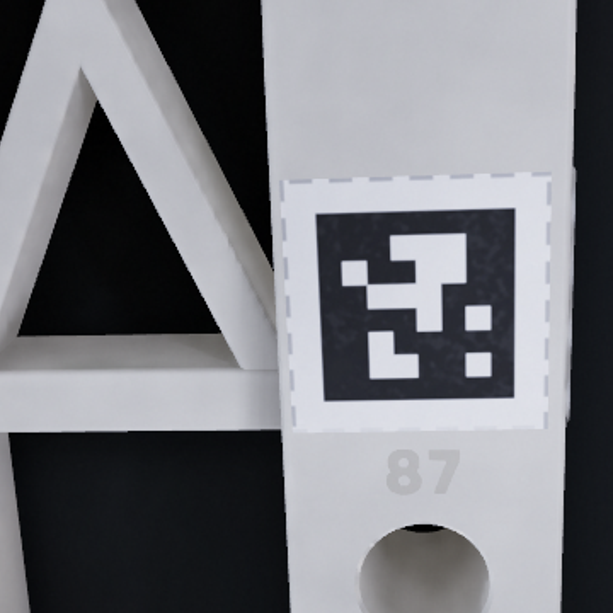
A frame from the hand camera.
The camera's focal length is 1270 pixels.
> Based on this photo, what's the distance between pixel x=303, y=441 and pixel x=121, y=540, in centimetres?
It comes to 4.9 centimetres.
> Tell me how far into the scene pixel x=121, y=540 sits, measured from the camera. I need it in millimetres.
173 millimetres or so.
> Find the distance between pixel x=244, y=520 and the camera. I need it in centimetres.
The depth is 17.1 centimetres.
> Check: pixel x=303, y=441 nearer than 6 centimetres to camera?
Nope.
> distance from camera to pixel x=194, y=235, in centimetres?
It's roughly 13.7 centimetres from the lens.
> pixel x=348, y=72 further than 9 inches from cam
Nope.
